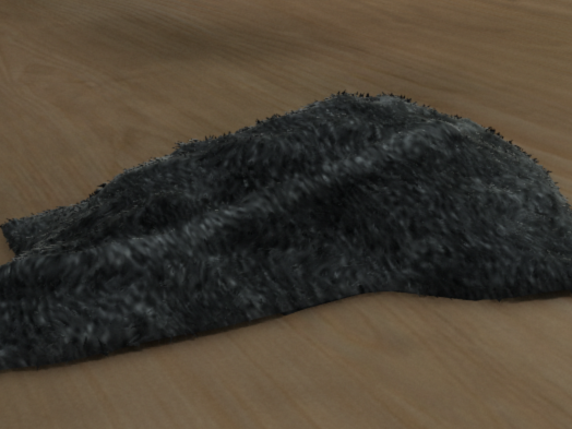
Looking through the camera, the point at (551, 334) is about 23.4 cm away.
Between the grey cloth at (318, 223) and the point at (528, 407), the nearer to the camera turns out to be the point at (528, 407).
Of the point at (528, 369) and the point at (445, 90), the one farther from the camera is the point at (445, 90).
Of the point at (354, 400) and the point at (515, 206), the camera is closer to the point at (354, 400).
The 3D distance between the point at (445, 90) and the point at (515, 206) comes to 17.4 cm.
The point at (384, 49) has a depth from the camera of 52.2 cm.
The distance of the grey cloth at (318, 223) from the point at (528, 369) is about 7.2 cm.
